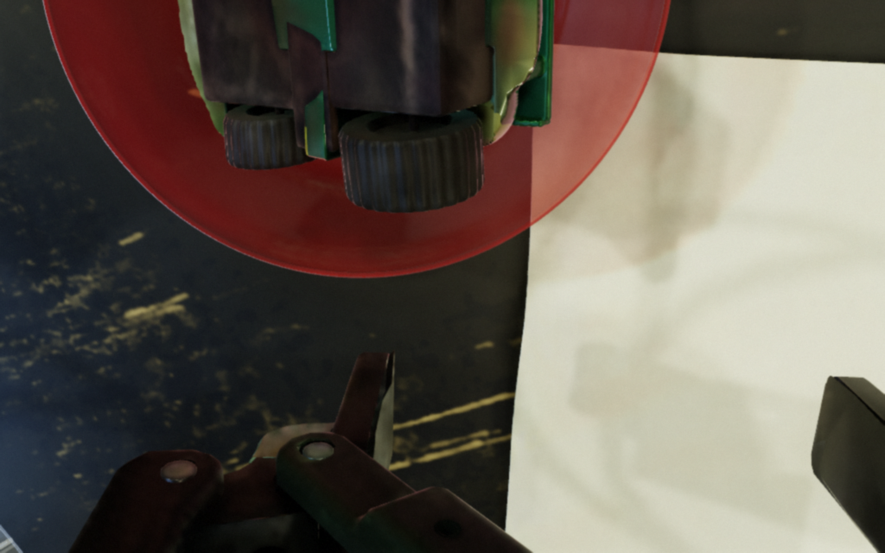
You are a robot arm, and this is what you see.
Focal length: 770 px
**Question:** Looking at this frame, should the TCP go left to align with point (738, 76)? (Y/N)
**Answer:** N

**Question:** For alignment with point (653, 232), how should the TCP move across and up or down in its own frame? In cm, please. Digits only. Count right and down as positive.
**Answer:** (+2.1, -2.2)

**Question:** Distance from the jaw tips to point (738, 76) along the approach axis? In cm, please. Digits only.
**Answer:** 4.4

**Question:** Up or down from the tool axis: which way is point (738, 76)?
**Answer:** up

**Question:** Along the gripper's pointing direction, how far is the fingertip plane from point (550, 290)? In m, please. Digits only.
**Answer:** 0.043

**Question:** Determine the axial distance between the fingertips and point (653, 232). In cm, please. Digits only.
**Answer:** 4.4

